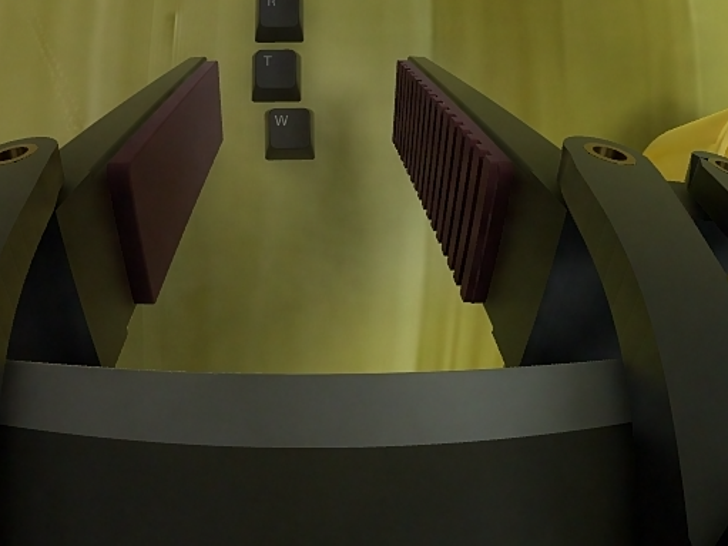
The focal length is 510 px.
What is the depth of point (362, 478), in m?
0.021
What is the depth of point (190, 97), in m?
0.088
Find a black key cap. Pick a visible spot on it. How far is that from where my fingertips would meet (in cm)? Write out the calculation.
Where the fingertips would meet: at (307, 99), depth ≈ 12.1 cm
Black key cap: at (284, 137), depth ≈ 16.9 cm
Forward = object depth - fingertip depth = 16.9 - 12.1 = 4.8 cm
Right of the fingertips ≈ -0.7 cm
Down from the fingertips ≈ -0.2 cm
Distance = √(forward² + right² + down²) = √(4.8² + (-0.7)² + (-0.2)²) = 4.9 cm
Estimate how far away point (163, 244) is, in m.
0.073
